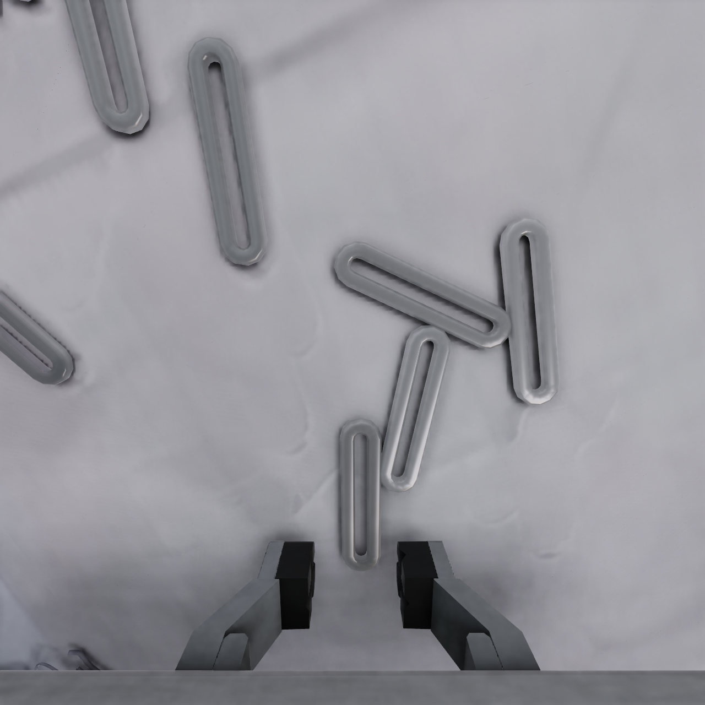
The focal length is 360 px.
State whether the loose link at pixel (65, 365) appears left or right of the gripper.
Left.

Where is the spot at (283, 32) relative to my fingertips, in my own frame?
Left by 1 inch, up by 6 inches and forward by 0 inches.

Is the grey oval link at pixel (511, 238) to the gripper's left or to its right?
Right.

